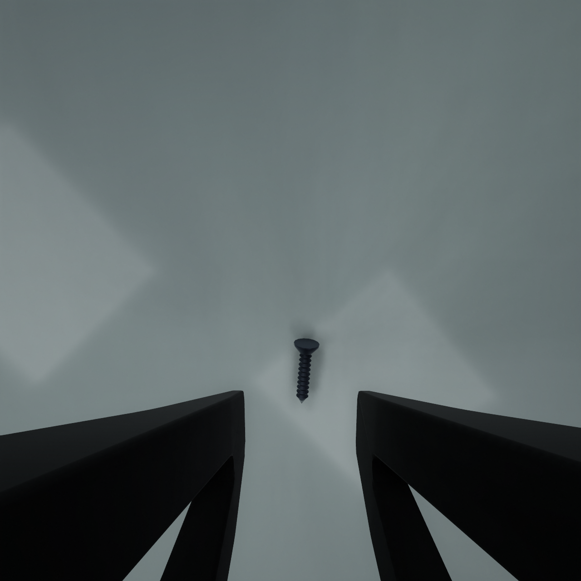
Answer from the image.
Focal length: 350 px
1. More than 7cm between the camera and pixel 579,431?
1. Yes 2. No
2
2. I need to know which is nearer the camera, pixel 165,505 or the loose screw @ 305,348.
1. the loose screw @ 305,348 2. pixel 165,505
2
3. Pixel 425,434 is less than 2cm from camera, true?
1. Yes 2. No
2
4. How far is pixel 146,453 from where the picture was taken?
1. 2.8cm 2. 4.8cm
1
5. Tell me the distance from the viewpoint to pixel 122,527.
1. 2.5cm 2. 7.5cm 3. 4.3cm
1
